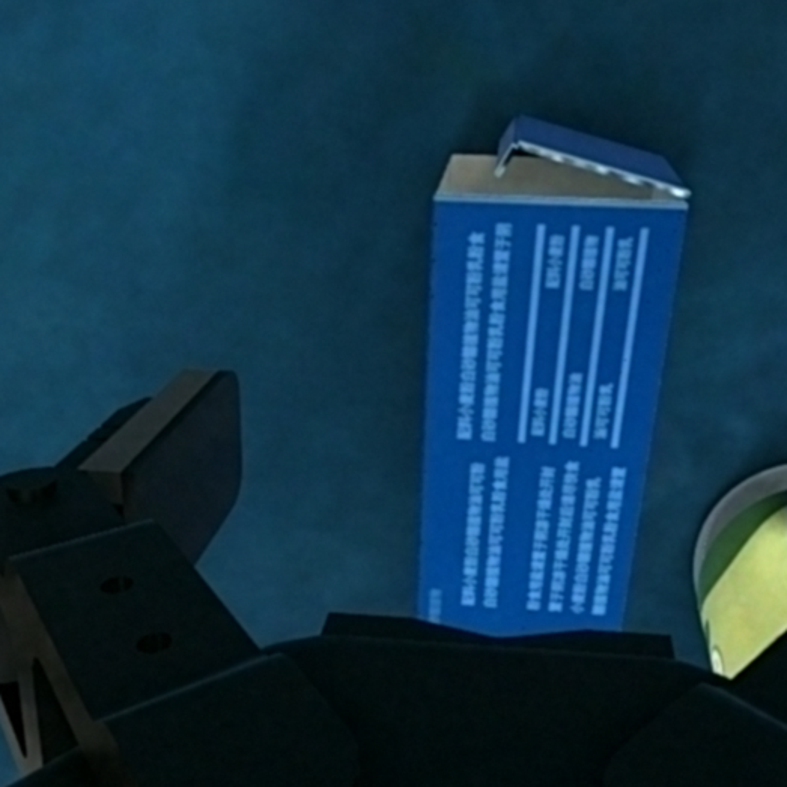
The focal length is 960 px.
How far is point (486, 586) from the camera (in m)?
0.223
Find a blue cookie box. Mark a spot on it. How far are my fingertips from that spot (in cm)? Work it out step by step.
Where the fingertips would meet: at (518, 431), depth: about 15.2 cm
Blue cookie box: at (524, 363), depth: about 20.4 cm
Ahead = object depth - fingertip depth = 20.4 - 15.2 = 5.2 cm
Right of the fingertips: about 0.1 cm
Down from the fingertips: about -0.8 cm
Straight-line distance = sqrt(ahead^2 + right^2 + down^2) = sqrt(5.2^2 + 0.1^2 + (-0.8)^2) = 5.3 cm
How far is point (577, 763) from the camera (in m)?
0.069
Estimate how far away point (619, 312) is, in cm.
20.0
